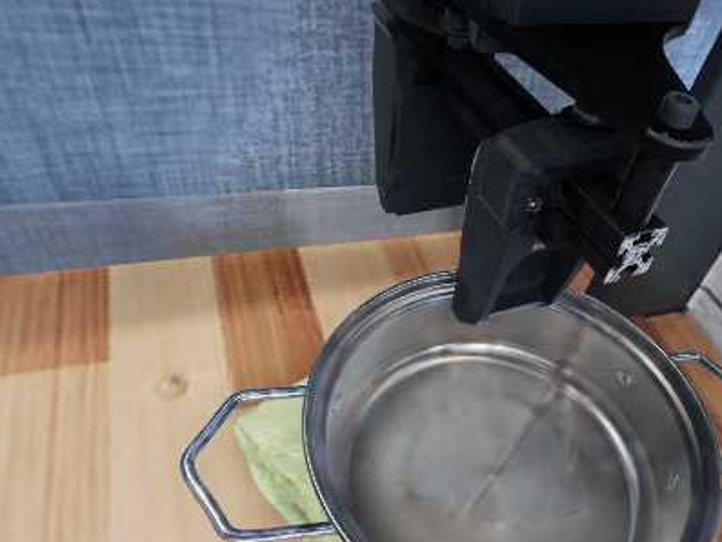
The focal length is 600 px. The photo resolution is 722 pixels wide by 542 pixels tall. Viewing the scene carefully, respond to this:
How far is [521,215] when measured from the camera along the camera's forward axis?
10.4 centimetres

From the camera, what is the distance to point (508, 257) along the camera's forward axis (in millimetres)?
113

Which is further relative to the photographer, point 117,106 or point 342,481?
point 117,106

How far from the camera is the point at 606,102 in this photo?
8.5 cm

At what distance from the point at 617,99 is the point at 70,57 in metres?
0.210

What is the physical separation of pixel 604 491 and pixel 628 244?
0.312 feet

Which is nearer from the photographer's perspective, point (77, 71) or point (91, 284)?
point (91, 284)

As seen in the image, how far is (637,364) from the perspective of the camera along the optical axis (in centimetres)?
15.6

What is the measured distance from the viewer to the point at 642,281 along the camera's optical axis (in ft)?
0.649

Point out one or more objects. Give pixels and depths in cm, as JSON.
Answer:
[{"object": "silver metal container", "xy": [515, 533], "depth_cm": 14.5}]

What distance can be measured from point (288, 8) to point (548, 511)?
199 mm

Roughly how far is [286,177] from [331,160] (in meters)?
0.022

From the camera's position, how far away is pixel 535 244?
4.43 inches

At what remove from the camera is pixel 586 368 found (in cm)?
17.4

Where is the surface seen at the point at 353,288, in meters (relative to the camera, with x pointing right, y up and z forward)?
(-0.001, -0.007, 0.219)

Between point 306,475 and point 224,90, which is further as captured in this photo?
point 224,90

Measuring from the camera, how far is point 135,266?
22.2 cm

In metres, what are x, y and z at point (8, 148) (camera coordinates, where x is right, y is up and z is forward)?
(-0.127, 0.044, 0.256)
